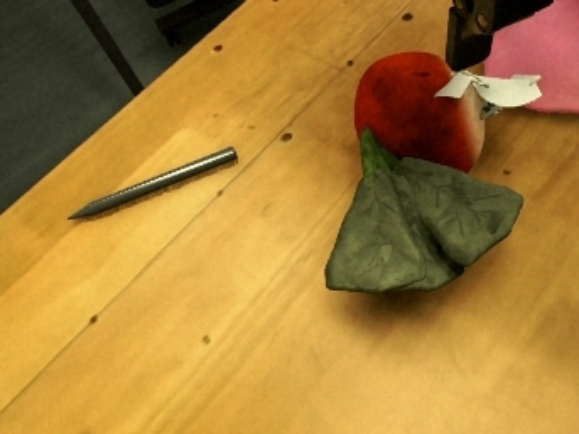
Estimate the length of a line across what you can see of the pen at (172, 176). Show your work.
True size: about 14.4 cm
Edges: (67, 219), (236, 151)
Size in pixels = sqrt((236 - 67)^2 + (219 - 151)^2) = 182 px
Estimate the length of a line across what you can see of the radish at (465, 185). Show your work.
True size: about 9.3 cm
Edges: (363, 168), (523, 196)
Size in pixels = sqrt((523 - 363)^2 + (196 - 168)^2) = 162 px
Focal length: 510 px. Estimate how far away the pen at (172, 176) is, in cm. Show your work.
Distance from the camera = focal length * true size / size in pixels = 510 * 14.4 / 182 = 40.4 cm
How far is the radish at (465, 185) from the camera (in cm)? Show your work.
Distance from the camera = focal length * true size / size in pixels = 510 * 9.3 / 162 = 29.3 cm
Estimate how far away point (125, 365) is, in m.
0.341
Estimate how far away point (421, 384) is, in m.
0.301
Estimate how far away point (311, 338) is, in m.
0.327
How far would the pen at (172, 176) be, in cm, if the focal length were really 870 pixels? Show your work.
Distance from the camera = focal length * true size / size in pixels = 870 * 14.4 / 182 = 68.8 cm
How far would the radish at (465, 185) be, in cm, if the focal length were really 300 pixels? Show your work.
Distance from the camera = focal length * true size / size in pixels = 300 * 9.3 / 162 = 17.2 cm
